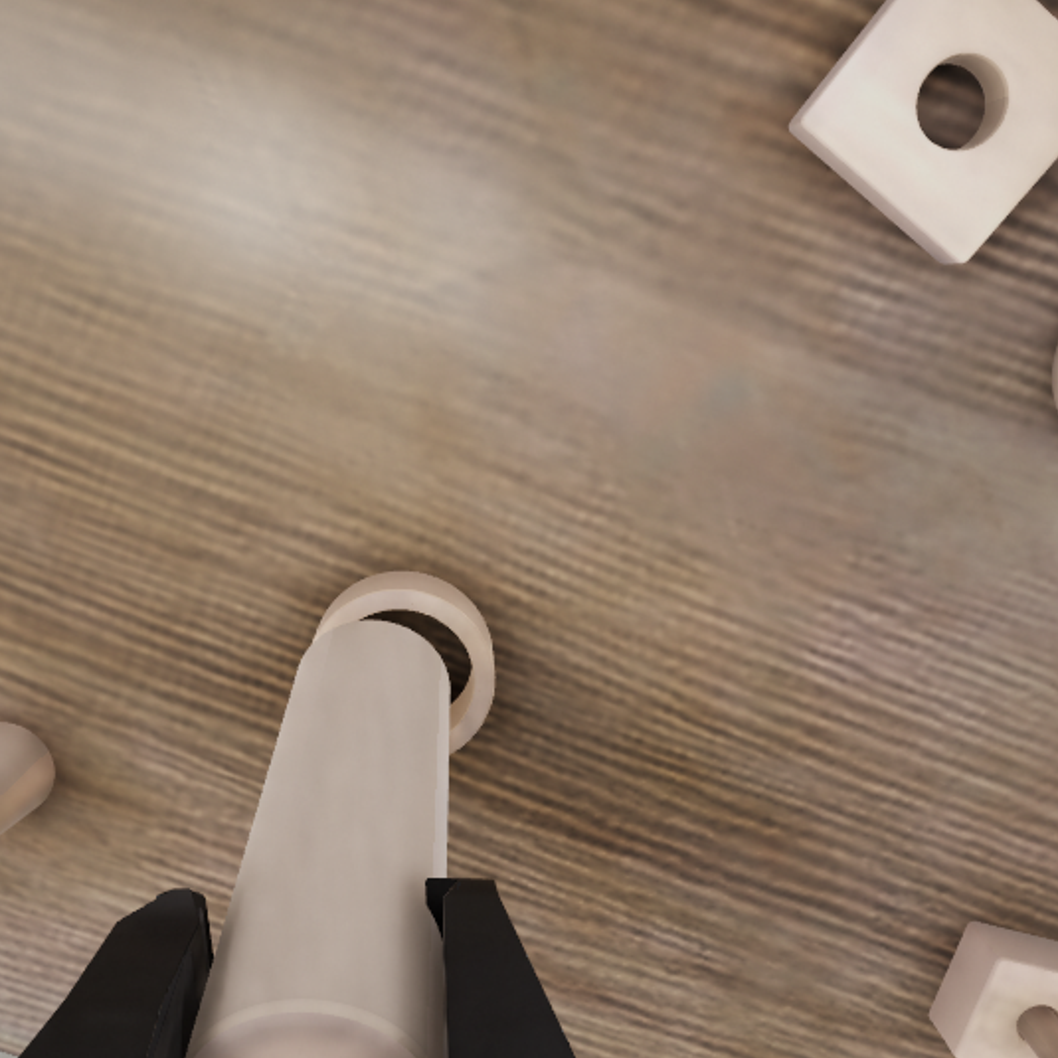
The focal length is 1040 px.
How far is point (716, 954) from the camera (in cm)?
25.3
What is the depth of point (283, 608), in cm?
23.4
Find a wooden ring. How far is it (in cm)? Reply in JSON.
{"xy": [364, 602], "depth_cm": 21.7}
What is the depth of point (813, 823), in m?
0.245
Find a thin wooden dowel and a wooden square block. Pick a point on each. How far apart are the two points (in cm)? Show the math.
Thin wooden dowel: pixel (1053, 1041), depth ≈ 22.9 cm
Wooden square block: pixel (871, 123), depth ≈ 19.8 cm
Difference in the image plane ≈ 19.8 cm
Depth difference = 22.9 - 19.8 = 3.1 cm
Total distance = √(difference in the image plane² + depth difference²) = √(19.8² + 3.1²) = 20.0 cm
